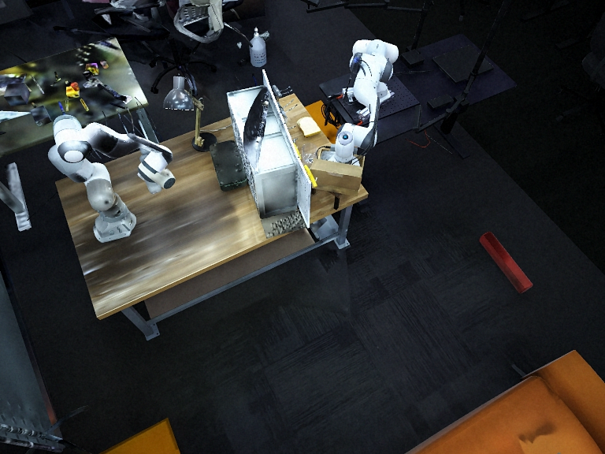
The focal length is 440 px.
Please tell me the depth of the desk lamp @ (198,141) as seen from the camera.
8.4 ft
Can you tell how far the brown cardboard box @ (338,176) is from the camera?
6.8 ft
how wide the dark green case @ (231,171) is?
0.5 ft
